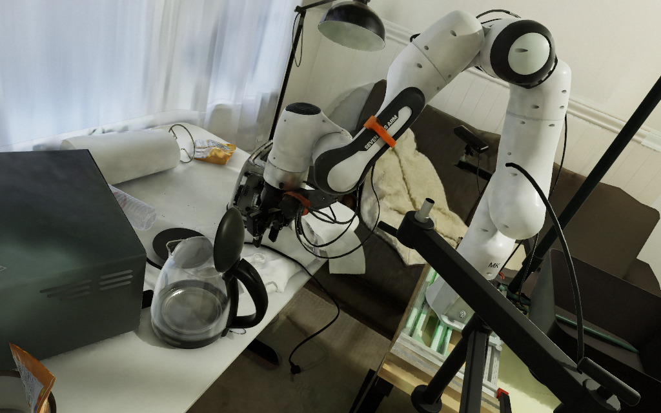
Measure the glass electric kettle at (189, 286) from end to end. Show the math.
Actual size ≈ 19.7 cm
Opposite edges: (152, 299), (252, 265)
Apparent size = √((252 - 152)² + (299 - 265)²) = 106 px
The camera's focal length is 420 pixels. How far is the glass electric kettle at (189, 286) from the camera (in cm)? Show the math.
Depth = focal length × actual size / apparent size = 420 × 19.7 / 106 = 78.1 cm
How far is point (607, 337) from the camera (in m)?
1.216
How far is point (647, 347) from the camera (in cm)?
120.7
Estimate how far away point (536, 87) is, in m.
0.788
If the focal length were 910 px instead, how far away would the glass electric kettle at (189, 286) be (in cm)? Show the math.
Depth = focal length × actual size / apparent size = 910 × 19.7 / 106 = 169.1 cm
